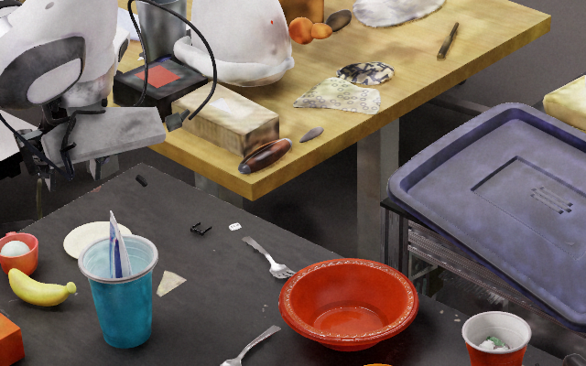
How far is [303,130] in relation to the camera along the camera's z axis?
217.6 cm

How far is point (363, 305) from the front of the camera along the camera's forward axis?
1.821 meters

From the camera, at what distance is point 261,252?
192.6 cm

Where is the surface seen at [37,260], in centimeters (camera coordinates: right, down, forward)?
(-35.2, 10.6, 190.9)

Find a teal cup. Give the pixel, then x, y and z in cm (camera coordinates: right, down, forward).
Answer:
(123, 306), at (-21.1, 15.4, 172.4)

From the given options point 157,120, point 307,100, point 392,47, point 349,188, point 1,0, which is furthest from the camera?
point 349,188

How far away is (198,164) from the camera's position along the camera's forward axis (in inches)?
83.61

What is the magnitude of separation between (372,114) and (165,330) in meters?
0.588

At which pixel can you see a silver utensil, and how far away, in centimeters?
(275, 268), 190.2 centimeters

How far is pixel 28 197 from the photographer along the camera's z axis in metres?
3.481

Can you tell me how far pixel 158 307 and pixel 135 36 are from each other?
76.7 cm

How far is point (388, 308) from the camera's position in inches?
70.74

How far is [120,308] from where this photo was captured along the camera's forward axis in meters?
1.725

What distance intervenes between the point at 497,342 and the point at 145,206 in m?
0.630

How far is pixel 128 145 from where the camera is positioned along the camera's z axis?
154.3 cm

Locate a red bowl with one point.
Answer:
(324, 315)

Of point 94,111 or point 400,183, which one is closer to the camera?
point 94,111

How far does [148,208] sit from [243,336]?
0.341m

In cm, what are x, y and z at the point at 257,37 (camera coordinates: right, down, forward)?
(-5.6, -23.3, 221.1)

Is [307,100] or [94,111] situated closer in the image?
[94,111]
